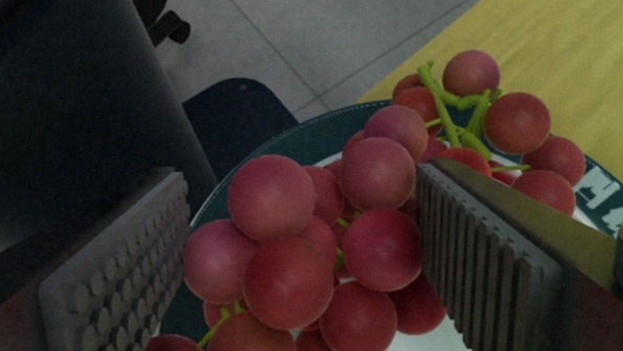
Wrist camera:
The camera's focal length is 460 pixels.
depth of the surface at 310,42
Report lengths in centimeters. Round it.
around 115 centimeters
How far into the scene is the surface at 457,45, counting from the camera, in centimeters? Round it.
around 24 centimeters
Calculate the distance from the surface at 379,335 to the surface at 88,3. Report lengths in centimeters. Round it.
around 15 centimeters
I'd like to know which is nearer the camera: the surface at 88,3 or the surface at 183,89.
the surface at 88,3
